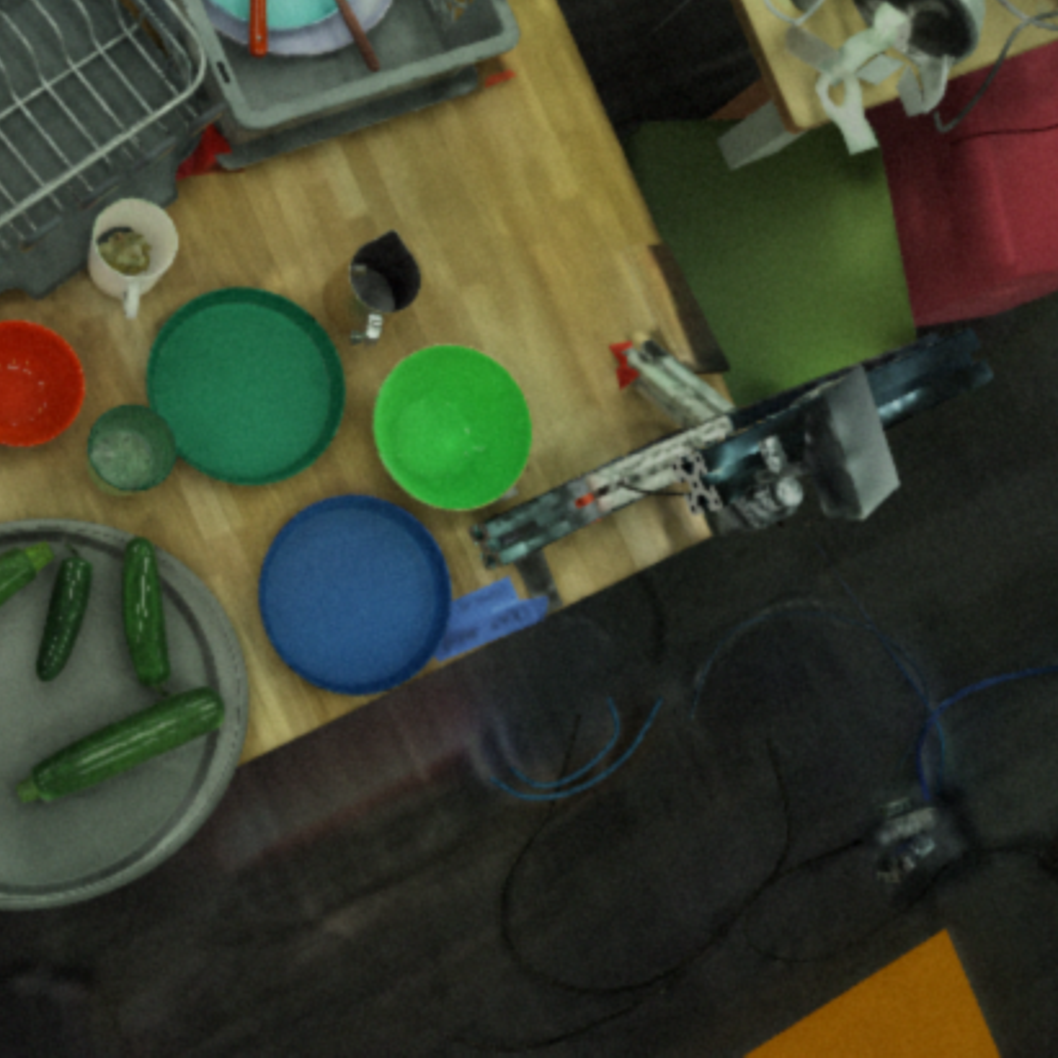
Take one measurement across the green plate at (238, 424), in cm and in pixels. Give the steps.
Real span ≈ 18.8 cm
Endpoints: (196, 296), (299, 473)
Span in the image = √((299 - 196)² + (473 - 296)²) = 205 px
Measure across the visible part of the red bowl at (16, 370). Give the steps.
Real span ≈ 10.9 cm
Endpoints: (18, 319), (18, 446)
Span in the image = 446 - 319 = 127 px
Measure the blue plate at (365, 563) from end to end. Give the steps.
Real span ≈ 18.6 cm
Endpoints: (354, 495), (354, 696)
Span in the image = 696 - 495 = 201 px
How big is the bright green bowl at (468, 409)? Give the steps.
Real span ≈ 15.9 cm
Endpoints: (392, 366), (513, 487)
Span in the image = √((513 - 392)² + (487 - 366)²) = 171 px
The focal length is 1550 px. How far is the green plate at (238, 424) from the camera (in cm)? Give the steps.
Depth = focal length · real span / span in the image = 1550 · 18.8 / 205 = 142.1 cm
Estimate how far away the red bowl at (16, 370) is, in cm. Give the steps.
Depth = focal length · real span / span in the image = 1550 · 10.9 / 127 = 133.0 cm
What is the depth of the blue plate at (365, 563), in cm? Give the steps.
Depth = focal length · real span / span in the image = 1550 · 18.6 / 201 = 143.4 cm
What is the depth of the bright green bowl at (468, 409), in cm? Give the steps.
Depth = focal length · real span / span in the image = 1550 · 15.9 / 171 = 144.1 cm
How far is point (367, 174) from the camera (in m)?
1.51
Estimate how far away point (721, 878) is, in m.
2.32
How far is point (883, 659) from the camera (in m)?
2.48
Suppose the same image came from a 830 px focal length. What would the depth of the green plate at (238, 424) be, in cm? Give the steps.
Depth = focal length · real span / span in the image = 830 · 18.8 / 205 = 76.1 cm
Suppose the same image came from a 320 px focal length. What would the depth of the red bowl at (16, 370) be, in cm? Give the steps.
Depth = focal length · real span / span in the image = 320 · 10.9 / 127 = 27.5 cm
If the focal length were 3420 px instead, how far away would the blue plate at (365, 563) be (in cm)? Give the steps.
Depth = focal length · real span / span in the image = 3420 · 18.6 / 201 = 316.5 cm
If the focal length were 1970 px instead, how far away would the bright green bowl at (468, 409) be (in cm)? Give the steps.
Depth = focal length · real span / span in the image = 1970 · 15.9 / 171 = 183.2 cm
